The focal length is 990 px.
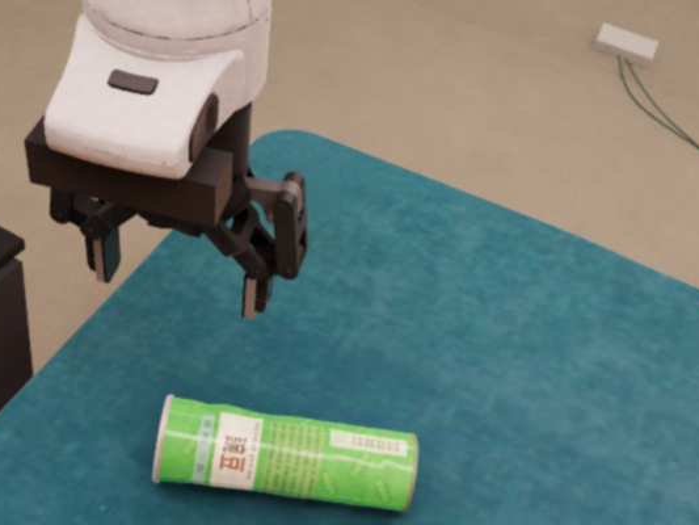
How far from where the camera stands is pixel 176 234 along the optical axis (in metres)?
1.017

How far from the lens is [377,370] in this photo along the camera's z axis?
933mm

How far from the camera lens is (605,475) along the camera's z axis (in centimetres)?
89.1

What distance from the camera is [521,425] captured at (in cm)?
91.5

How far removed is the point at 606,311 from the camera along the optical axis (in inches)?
40.94

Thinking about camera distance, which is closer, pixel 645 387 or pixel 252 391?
pixel 252 391

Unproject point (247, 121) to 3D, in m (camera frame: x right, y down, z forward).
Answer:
(-0.052, -0.072, 0.509)

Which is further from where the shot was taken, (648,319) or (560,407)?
(648,319)

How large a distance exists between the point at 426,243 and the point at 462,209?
7.7 centimetres

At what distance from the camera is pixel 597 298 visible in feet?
3.450

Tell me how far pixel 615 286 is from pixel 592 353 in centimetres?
10.9

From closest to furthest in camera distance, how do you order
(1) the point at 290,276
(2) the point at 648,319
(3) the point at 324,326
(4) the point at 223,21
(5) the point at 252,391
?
(4) the point at 223,21
(1) the point at 290,276
(5) the point at 252,391
(3) the point at 324,326
(2) the point at 648,319

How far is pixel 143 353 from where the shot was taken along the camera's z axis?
2.962ft

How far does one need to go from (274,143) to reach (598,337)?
42.4 centimetres

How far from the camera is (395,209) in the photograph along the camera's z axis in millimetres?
1100

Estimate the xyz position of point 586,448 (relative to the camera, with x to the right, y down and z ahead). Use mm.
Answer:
(218, 170, 909)

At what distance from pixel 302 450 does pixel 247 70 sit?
1.294 ft
